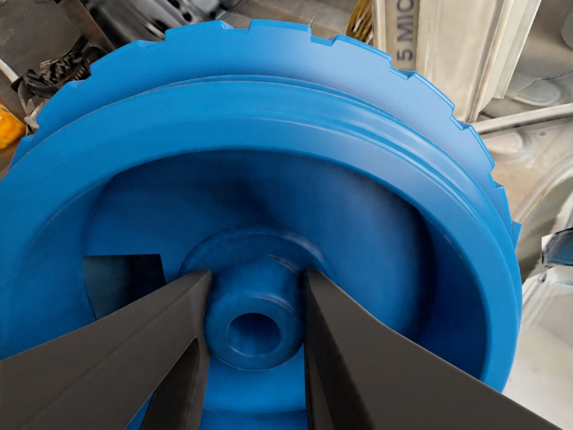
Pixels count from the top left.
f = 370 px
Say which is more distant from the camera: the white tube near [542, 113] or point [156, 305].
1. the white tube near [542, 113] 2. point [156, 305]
1. the white tube near [542, 113]
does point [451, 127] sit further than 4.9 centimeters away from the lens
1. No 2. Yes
2. Yes
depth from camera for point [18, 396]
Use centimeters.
2.9 centimeters
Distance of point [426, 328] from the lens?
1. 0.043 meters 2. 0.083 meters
2. 0.083 meters
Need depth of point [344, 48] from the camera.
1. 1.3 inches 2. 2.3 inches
2. 2.3 inches
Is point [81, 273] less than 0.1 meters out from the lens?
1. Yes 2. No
1. Yes
